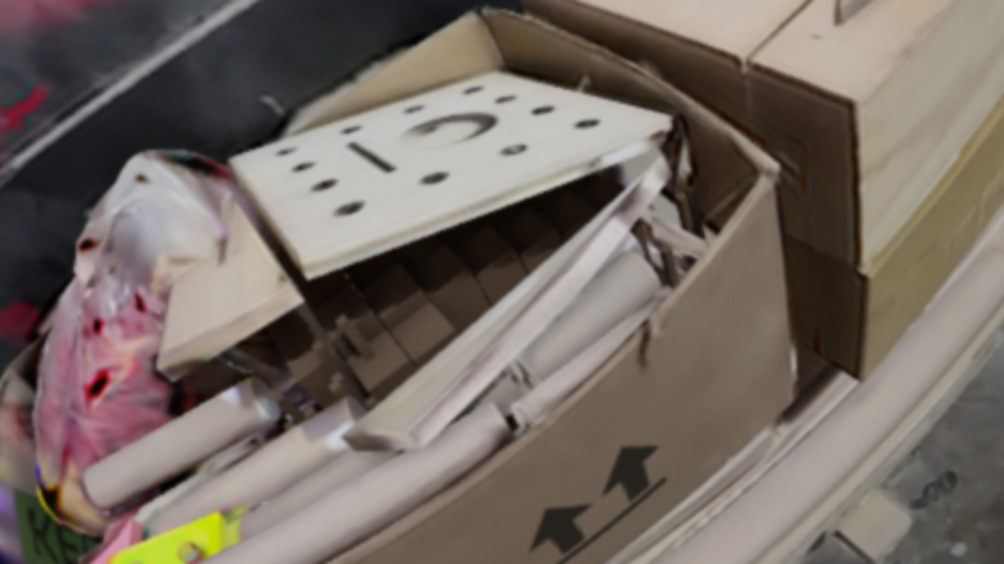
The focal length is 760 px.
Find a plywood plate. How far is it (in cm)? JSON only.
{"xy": [480, 136], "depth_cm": 30.5}
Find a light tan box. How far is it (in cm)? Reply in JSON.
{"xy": [906, 97], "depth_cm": 24.0}
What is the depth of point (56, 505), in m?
0.274
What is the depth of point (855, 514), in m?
0.617
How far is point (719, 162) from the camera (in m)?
0.275
